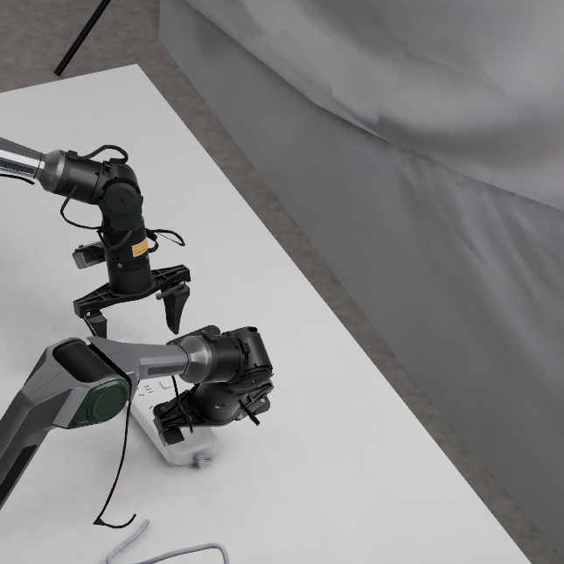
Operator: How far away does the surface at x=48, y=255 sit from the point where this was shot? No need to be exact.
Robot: 3.5 meters
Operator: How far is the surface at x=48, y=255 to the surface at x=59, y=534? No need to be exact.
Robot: 0.6 meters
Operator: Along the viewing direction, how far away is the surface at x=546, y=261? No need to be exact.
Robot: 3.9 meters
